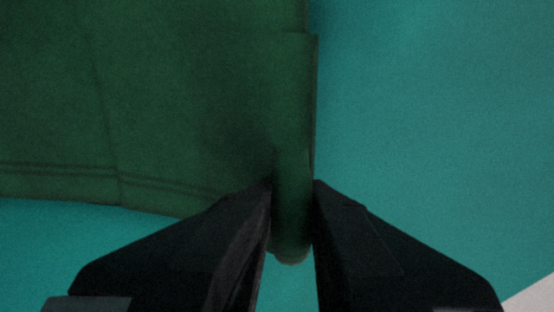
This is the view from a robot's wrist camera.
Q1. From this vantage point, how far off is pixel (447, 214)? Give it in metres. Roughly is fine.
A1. 0.21 metres.

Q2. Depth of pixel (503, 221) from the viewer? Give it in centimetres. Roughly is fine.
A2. 21 centimetres.

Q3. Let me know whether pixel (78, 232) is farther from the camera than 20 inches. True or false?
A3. False.

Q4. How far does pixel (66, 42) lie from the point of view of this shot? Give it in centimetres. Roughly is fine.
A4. 17 centimetres.

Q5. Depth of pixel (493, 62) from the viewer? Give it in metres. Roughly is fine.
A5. 0.17 metres.

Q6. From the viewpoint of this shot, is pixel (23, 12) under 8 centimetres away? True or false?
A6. False.

